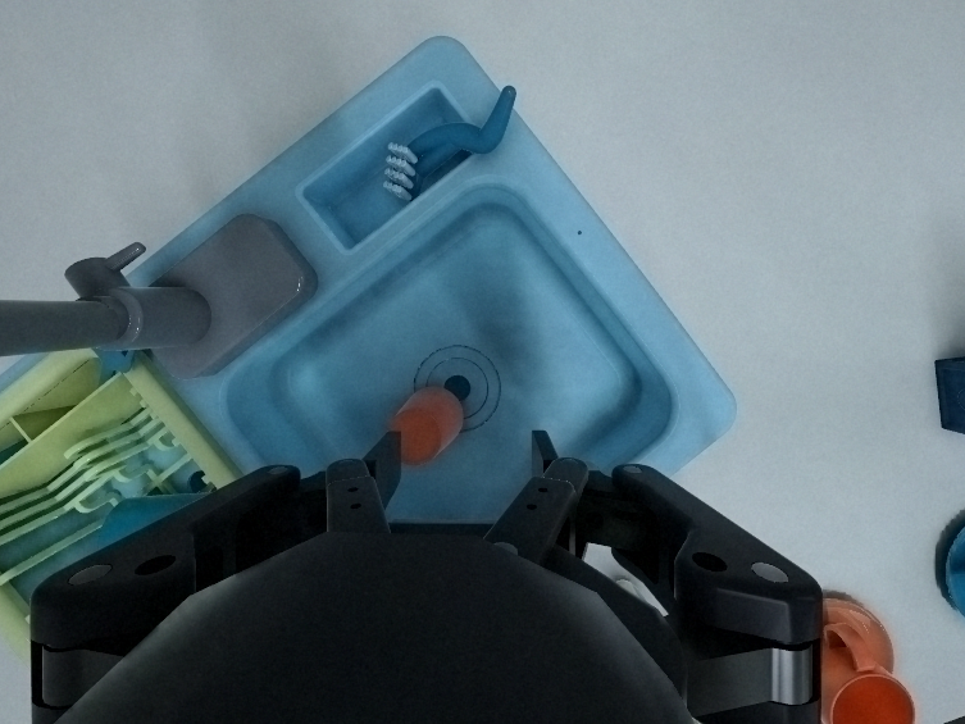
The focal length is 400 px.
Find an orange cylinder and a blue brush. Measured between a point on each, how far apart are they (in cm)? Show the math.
Orange cylinder: pixel (427, 438), depth ≈ 22.0 cm
Blue brush: pixel (437, 153), depth ≈ 21.1 cm
Difference in the image plane ≈ 15.3 cm
Depth difference = 22.0 - 21.1 = 0.9 cm
Total distance = √(difference in the image plane² + depth difference²) = √(15.3² + 0.9²) = 15.3 cm
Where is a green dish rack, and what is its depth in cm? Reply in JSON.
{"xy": [37, 408], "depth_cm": 21.6}
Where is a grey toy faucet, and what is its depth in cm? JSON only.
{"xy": [232, 286], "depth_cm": 19.5}
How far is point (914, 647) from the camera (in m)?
0.32
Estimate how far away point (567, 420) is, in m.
0.27
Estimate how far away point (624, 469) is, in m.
0.12
